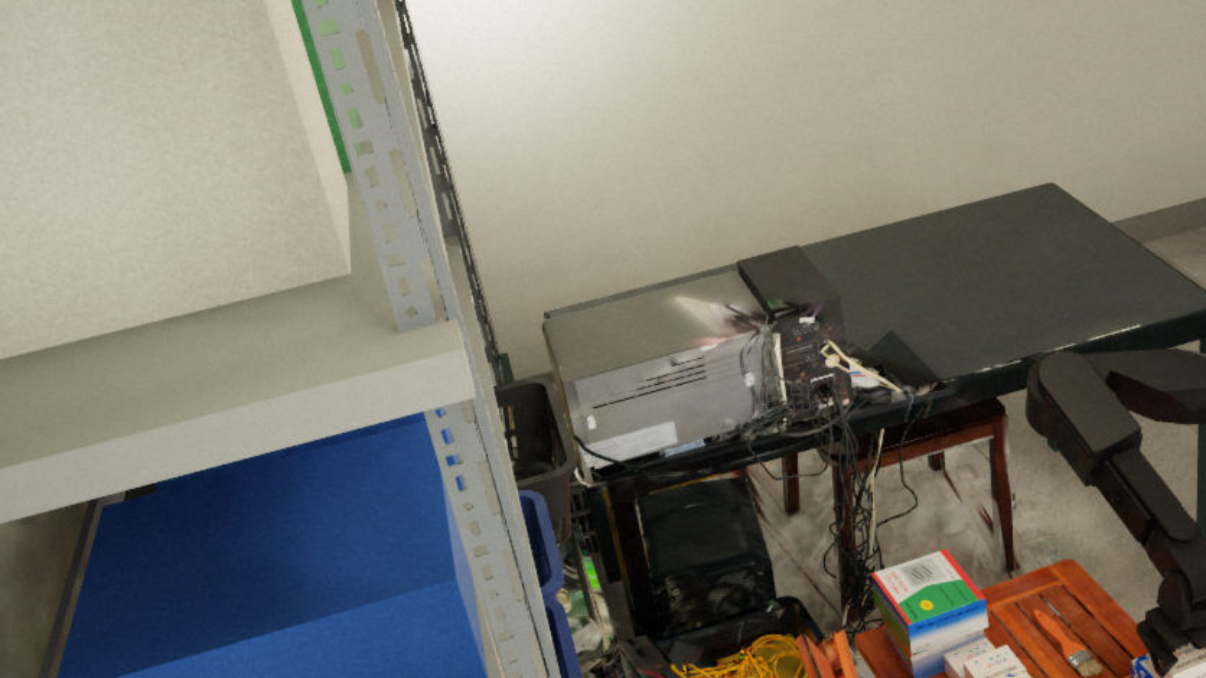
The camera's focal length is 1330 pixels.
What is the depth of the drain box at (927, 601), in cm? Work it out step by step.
Physical size ≈ 15.1 cm
Edges: (884, 616), (975, 585)
Size in pixels = √((975 − 884)² + (616 − 585)²) = 96 px
Depth = focal length × physical size ÷ size in pixels = 1330 × 15.1 ÷ 96 = 209.2 cm
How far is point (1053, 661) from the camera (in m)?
2.027
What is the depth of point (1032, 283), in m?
2.633
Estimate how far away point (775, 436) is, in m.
2.295
